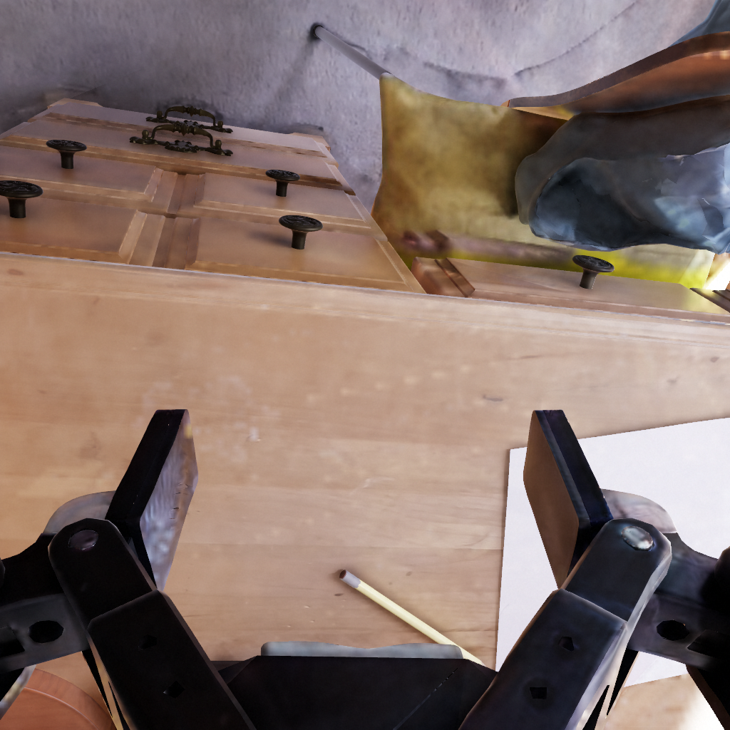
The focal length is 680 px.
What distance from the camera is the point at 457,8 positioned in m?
1.045

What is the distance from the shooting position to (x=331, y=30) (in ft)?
3.369

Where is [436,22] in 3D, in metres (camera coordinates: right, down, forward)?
(0.111, -0.528, 1.049)

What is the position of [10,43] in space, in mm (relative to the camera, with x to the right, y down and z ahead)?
(-501, -454, 960)

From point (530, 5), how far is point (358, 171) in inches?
14.41

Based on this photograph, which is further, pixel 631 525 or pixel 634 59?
pixel 634 59

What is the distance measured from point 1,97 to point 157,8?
26.1 centimetres

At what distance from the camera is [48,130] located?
0.702m

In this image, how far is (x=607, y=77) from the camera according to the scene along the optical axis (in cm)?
46.4

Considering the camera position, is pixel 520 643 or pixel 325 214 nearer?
pixel 520 643

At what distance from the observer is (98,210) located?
1.600 feet

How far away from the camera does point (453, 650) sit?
102 millimetres

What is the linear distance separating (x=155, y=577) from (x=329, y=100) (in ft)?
3.431

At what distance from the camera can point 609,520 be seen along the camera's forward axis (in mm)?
124

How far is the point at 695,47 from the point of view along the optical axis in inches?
14.19

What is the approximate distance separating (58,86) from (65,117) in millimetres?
258

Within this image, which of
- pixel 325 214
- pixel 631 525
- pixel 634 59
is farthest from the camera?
pixel 634 59
